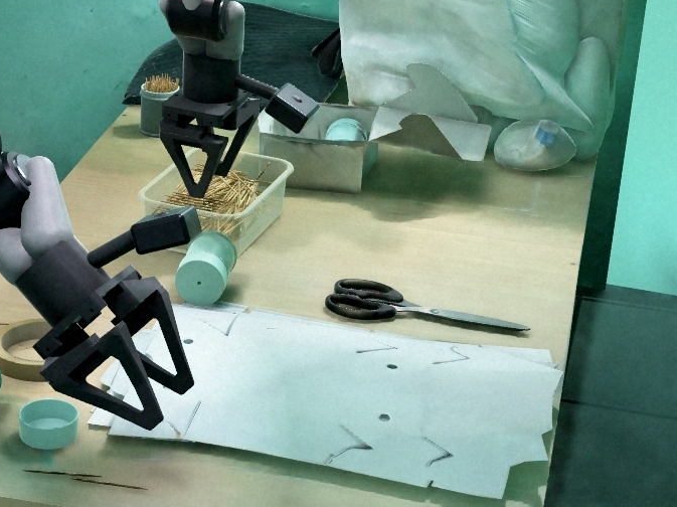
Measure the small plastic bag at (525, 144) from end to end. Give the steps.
Physical size: about 9.6 cm
Opposite edges: (495, 144), (575, 144)
Apparent size = 575 - 495 = 80 px
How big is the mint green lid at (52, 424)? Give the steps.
Physical size: about 4.8 cm
Opposite edges: (19, 424), (78, 424)
Apparent size = 78 - 19 = 59 px
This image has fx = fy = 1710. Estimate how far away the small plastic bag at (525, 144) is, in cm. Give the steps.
Distance from the camera = focal length * physical size / apparent size = 1710 * 9.6 / 80 = 205.2 cm
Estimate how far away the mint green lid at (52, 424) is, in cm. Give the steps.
Distance from the camera = focal length * physical size / apparent size = 1710 * 4.8 / 59 = 139.1 cm
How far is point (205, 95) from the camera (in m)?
1.676
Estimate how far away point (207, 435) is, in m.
1.395
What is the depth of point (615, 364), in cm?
217.3
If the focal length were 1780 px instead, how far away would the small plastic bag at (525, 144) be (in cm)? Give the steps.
Distance from the camera = focal length * physical size / apparent size = 1780 * 9.6 / 80 = 213.6 cm
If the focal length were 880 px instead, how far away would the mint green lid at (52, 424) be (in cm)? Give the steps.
Distance from the camera = focal length * physical size / apparent size = 880 * 4.8 / 59 = 71.6 cm
